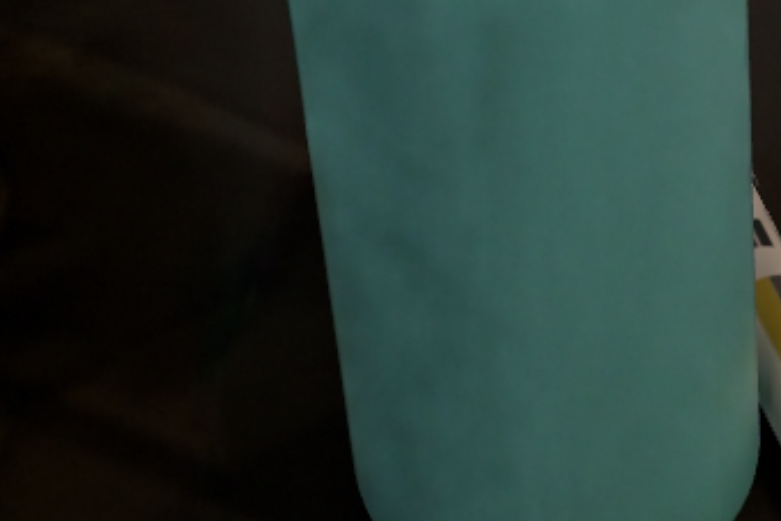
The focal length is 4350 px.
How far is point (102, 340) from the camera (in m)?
0.768
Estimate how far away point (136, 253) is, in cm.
78.1
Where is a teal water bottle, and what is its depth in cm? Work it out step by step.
Pixel: (612, 161)
Edges: (331, 306), (755, 295)
Size in pixels = √((755 − 331)² + (306 − 295)²) = 424 px
Actual size ≈ 6.8 cm
Distance from the camera = focal length × actual size / size in pixels = 4350 × 6.8 / 424 = 69.8 cm
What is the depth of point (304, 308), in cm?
77.1
